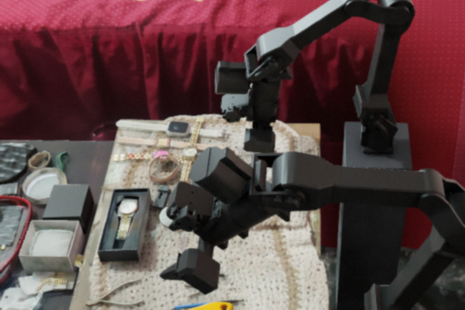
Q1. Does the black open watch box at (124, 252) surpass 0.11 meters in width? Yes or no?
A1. No.

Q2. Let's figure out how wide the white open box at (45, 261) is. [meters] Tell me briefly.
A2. Approximately 0.12 meters.

